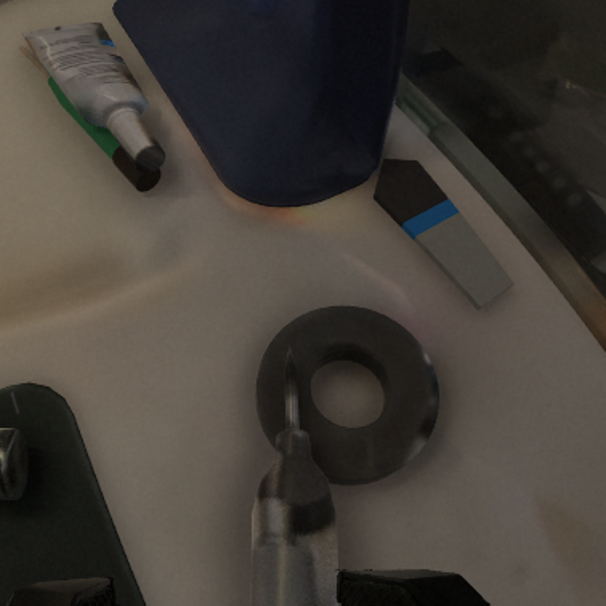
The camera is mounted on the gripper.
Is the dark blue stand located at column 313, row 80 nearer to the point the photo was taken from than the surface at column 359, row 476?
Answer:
No.
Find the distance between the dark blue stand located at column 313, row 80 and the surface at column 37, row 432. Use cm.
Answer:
Looks like 16.2 cm.
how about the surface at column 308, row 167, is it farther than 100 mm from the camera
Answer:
Yes.
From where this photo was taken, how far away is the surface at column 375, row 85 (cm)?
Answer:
19.0 cm or so.
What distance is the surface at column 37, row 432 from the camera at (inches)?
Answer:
Around 5.6 in.
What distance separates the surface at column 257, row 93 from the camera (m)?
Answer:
0.215 m from the camera.
